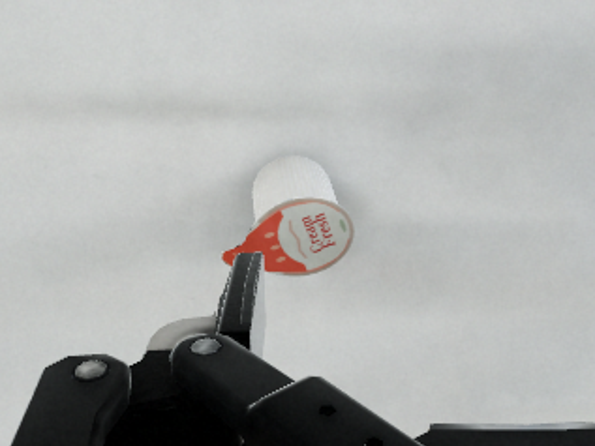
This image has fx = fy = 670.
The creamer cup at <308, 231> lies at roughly 221 millimetres from the camera.
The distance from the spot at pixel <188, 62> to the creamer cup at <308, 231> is 64 millimetres.
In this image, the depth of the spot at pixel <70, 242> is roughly 247 millimetres.
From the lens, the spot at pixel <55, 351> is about 284 millimetres away.
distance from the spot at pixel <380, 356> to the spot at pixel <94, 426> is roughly 237 millimetres
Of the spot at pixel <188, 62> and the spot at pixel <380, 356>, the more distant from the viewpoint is the spot at pixel <380, 356>.
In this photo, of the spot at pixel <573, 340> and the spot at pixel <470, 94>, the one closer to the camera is the spot at pixel <470, 94>.
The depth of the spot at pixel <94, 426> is 96 millimetres.
